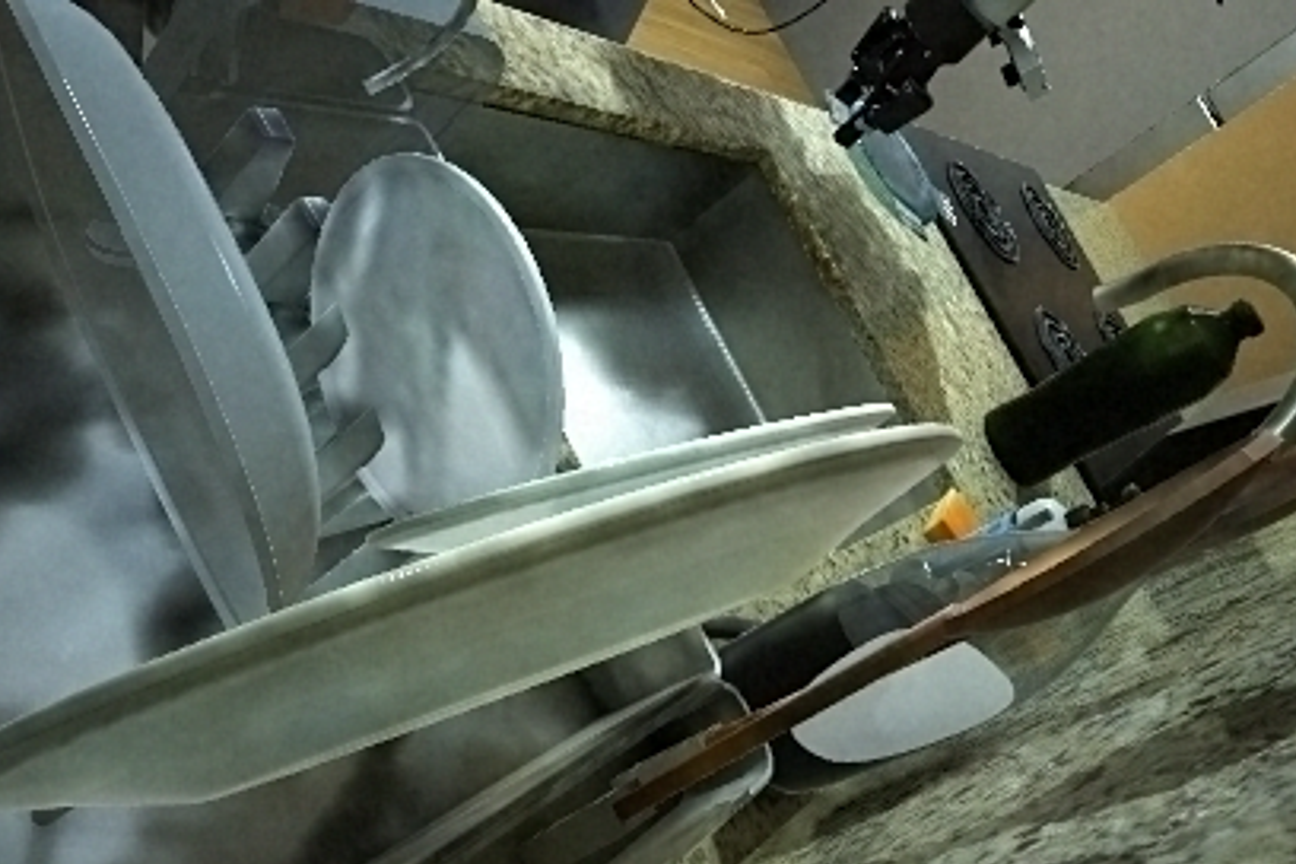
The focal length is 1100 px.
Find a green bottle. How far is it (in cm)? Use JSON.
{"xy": [1078, 414], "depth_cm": 112.1}
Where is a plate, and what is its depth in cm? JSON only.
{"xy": [214, 713], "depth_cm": 18.0}
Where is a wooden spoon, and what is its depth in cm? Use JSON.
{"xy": [1199, 490], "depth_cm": 27.8}
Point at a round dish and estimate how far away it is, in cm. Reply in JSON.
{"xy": [90, 109], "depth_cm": 24.7}
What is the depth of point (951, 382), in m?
1.186
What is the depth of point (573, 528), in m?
0.167
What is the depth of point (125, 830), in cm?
34.3
